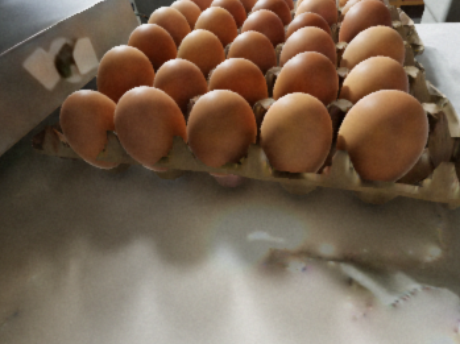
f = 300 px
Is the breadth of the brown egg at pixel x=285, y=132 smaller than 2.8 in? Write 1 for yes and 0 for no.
1
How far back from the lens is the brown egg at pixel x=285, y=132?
6 in
